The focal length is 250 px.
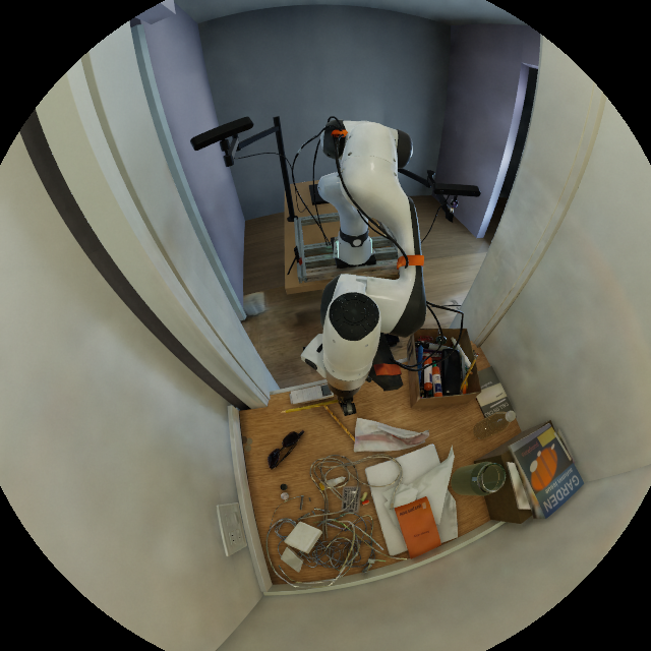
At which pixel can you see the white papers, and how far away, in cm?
(446, 529), 47.1 cm

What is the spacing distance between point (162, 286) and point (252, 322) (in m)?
1.608

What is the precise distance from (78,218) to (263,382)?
0.648 meters

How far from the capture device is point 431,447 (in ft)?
2.041

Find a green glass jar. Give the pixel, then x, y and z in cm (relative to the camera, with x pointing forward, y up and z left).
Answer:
(486, 478), at (49.6, -42.2, -44.4)

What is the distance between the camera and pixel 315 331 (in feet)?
5.860

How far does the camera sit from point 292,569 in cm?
44.9

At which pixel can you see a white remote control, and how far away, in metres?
(319, 395), 0.742 metres

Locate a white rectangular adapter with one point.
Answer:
[303,535]

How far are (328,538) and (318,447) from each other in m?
0.278

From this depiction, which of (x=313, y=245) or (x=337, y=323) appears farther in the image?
(x=313, y=245)

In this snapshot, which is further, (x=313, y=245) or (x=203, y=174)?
(x=203, y=174)

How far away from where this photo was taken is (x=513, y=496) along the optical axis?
0.388m

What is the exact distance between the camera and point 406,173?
1.038 m

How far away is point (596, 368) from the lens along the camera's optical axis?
0.324 metres

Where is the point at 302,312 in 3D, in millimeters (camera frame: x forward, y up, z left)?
(1887, 96, 173)

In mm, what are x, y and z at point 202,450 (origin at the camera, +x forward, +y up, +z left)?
(458, -275, 270)

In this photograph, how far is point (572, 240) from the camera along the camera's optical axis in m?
0.342

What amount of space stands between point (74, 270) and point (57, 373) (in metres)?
0.138

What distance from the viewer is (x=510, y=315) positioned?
0.624 metres

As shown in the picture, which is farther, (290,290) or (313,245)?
(313,245)
